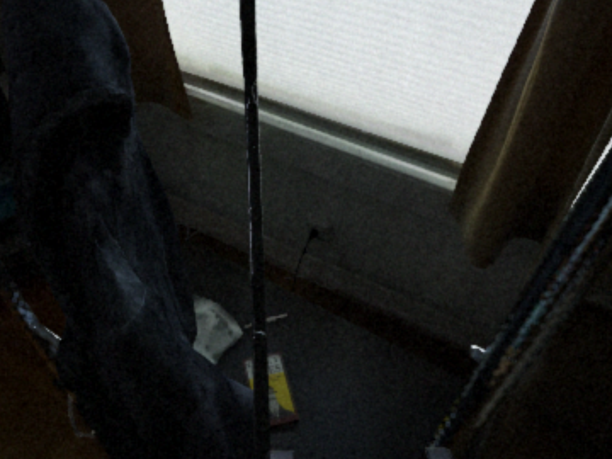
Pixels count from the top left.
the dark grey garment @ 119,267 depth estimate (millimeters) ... 254
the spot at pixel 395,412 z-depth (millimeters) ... 1278
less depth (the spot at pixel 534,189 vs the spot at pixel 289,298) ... spot at pixel 534,189
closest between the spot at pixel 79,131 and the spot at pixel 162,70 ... spot at pixel 79,131
